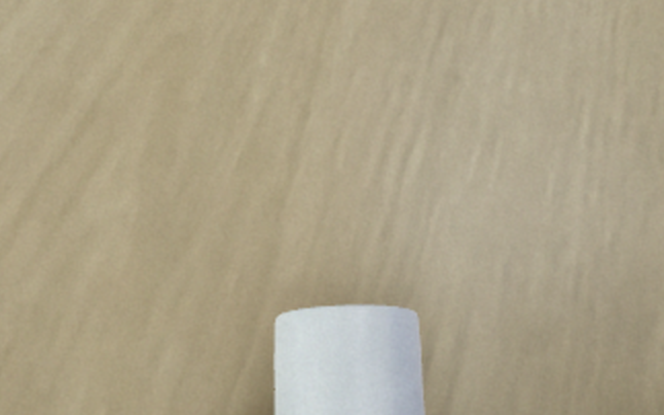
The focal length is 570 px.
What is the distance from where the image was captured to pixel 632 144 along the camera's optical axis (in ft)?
0.367

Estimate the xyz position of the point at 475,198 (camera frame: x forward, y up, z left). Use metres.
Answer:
(0.109, 0.003, -0.028)

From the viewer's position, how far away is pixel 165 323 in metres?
0.104

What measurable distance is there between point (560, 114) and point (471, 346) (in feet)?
0.163

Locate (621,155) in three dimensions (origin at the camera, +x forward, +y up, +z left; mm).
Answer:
(111, 11, -57)

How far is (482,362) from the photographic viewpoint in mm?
101

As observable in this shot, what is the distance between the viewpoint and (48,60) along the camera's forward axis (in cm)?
12.1

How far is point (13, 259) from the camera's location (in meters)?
0.108

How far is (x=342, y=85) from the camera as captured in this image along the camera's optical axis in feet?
0.386

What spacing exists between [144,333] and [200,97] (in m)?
0.047

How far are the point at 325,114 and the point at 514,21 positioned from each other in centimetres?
4.8

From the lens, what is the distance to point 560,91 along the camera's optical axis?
0.380 feet

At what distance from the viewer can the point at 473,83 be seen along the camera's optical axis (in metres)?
0.117

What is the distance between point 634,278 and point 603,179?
0.019 m

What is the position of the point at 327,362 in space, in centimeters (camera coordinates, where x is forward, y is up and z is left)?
(6.6, -1.6, 0.0)

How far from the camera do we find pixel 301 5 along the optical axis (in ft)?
0.407
